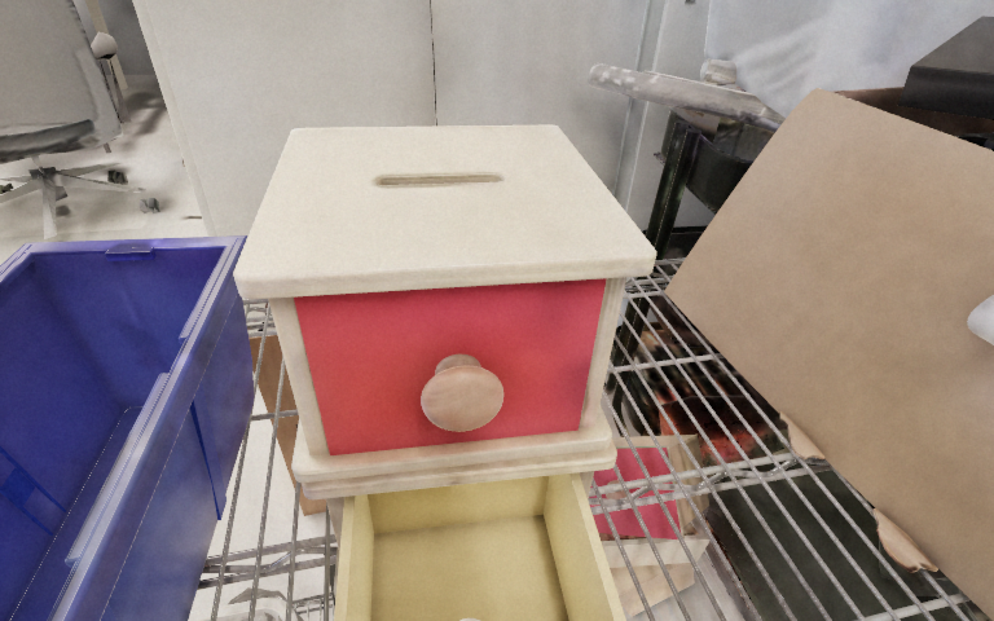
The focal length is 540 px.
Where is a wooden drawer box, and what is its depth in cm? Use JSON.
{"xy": [471, 344], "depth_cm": 21.6}
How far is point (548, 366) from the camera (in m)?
0.230
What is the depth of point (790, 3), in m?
0.711
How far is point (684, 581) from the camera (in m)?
0.713
